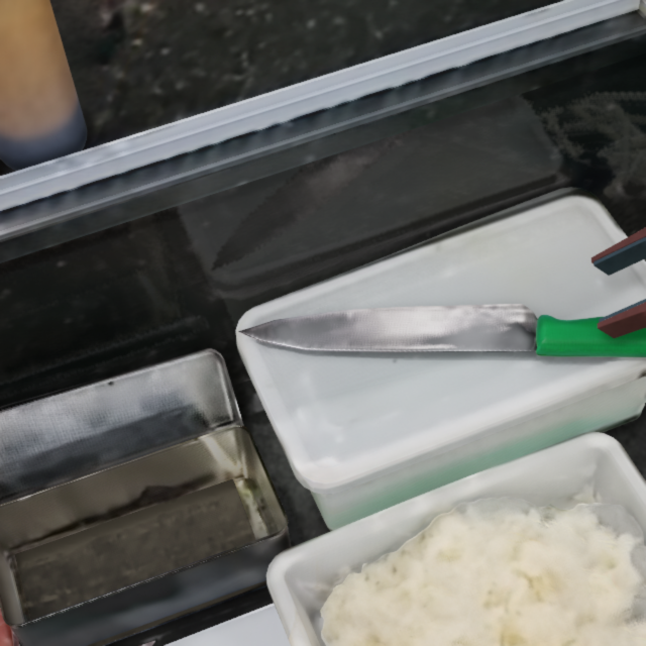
more distant of the surface at (13, 112) / the surface at (630, 173): The surface at (630, 173)
range to the kitchen knife @ (326, 329): 38 inches
range to the surface at (628, 39): 36 inches
depth of the surface at (510, 197): 41 inches
distance camera to the surface at (371, 262): 40 inches
the surface at (218, 534) camera range: 39 inches
3D dist the kitchen knife @ (326, 329) to the surface at (218, 534): 7 inches
lens-to-surface at (422, 299) distance: 39 inches
